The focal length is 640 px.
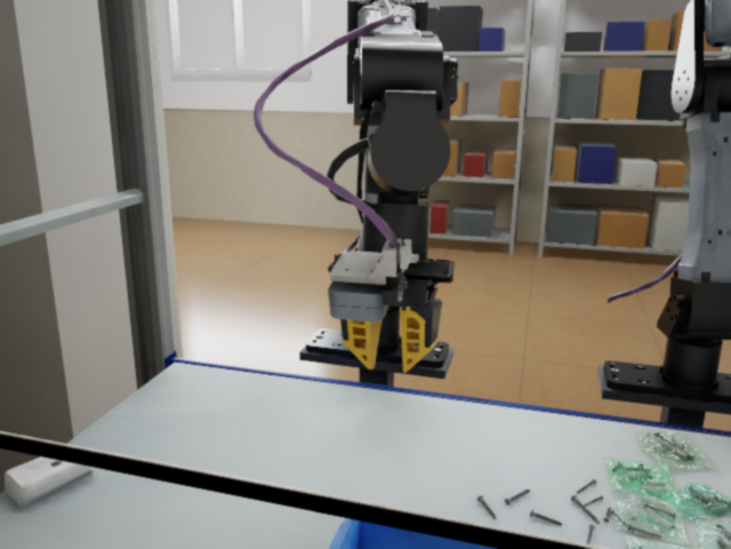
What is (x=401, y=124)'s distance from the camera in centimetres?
45.1

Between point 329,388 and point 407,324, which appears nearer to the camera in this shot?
point 407,324

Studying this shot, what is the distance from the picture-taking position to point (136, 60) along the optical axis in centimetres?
78.2

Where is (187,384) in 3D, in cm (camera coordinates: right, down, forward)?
(-23.1, 14.3, 83.7)

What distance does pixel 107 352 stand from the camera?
1.475 metres

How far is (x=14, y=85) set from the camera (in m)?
1.182

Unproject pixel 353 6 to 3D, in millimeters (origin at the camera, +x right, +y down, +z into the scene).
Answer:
(-13, -298, 716)

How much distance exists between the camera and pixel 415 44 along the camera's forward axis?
0.528 meters

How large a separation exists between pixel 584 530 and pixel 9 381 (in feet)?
4.144

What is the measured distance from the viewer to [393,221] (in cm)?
52.6

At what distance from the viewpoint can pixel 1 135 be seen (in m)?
1.220

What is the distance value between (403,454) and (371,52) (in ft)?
1.338

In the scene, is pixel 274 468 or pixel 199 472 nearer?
pixel 199 472

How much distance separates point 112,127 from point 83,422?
2.763 feet

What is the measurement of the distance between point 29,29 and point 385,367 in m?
0.906

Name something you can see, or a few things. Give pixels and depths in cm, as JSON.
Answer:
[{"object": "filled green bag", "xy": [656, 443], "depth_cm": 69.4}, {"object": "pale green bag", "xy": [657, 515], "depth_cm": 57.9}]

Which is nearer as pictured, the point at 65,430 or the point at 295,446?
the point at 295,446

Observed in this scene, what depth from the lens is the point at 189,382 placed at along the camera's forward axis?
0.843 meters
